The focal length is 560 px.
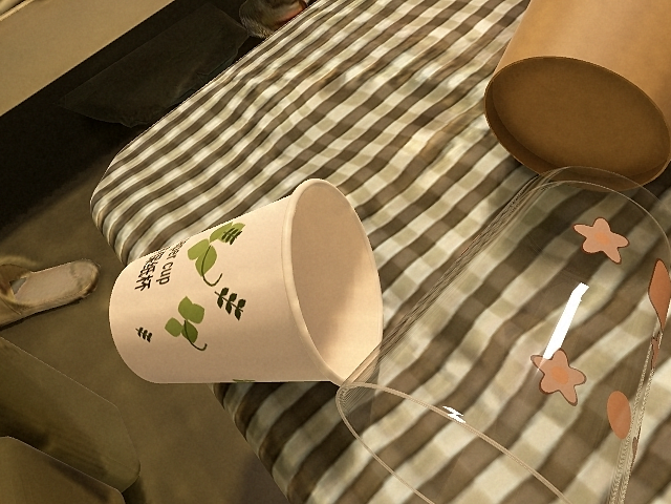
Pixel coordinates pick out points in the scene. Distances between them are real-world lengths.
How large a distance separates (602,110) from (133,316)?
0.18m

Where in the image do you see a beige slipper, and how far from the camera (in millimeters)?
(13,289), 1101 millimeters

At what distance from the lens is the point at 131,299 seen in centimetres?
20.2

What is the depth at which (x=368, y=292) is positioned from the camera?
0.744ft

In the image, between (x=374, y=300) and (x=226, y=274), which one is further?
(x=374, y=300)

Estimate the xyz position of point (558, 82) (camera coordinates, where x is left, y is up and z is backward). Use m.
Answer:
(-0.080, 0.061, -0.200)

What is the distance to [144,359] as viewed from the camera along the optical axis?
0.20m

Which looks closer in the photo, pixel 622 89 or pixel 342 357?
pixel 622 89

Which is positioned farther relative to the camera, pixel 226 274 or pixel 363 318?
pixel 363 318

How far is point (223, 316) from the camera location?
0.18m

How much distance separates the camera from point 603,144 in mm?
213

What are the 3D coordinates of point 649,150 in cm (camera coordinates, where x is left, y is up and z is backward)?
(-11.5, 3.7, -20.2)

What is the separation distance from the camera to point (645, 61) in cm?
17.4

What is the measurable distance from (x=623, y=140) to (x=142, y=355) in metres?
0.19

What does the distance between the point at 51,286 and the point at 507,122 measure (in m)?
1.04

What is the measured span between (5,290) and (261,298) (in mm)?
1055

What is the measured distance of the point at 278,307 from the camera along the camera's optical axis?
0.553 feet

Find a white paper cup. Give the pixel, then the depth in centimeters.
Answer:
(306, 277), 23.6 centimeters

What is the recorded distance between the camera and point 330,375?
0.17 meters

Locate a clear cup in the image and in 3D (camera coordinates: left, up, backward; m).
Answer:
[557,385], at (-0.048, -0.029, -0.119)
